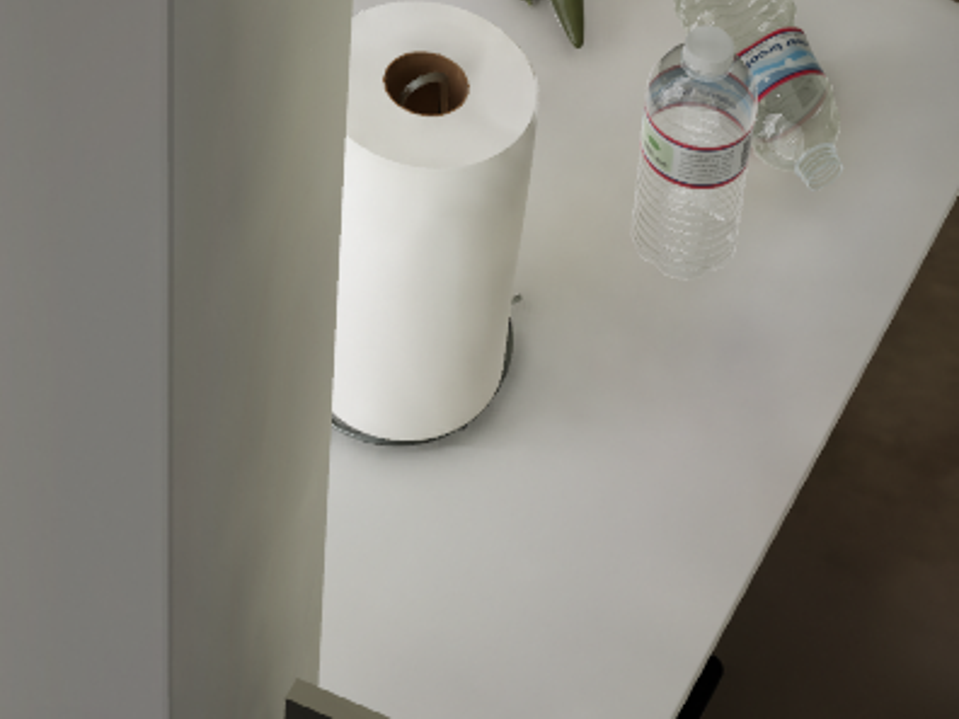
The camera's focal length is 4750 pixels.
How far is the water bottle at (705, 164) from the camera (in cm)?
276.4
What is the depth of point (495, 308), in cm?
269.5
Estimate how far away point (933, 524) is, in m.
3.638
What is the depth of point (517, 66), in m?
2.592
